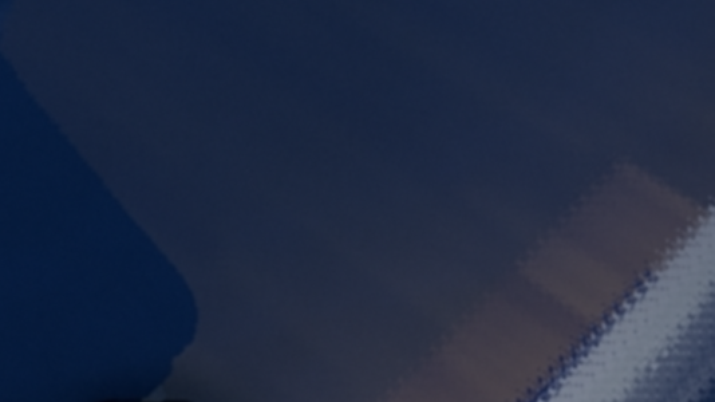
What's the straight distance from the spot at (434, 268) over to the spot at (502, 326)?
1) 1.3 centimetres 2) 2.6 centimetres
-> 1
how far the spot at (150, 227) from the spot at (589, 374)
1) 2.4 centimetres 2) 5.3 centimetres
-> 2
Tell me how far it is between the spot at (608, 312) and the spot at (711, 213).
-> 1.1 centimetres
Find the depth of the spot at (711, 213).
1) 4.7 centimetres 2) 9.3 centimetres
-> 2
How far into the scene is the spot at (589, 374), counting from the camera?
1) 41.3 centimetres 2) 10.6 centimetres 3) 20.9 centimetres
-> 2
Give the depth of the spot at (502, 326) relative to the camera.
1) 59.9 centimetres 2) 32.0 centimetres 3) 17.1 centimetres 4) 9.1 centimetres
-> 4
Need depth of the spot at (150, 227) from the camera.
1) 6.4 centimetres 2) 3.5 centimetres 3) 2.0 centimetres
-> 1
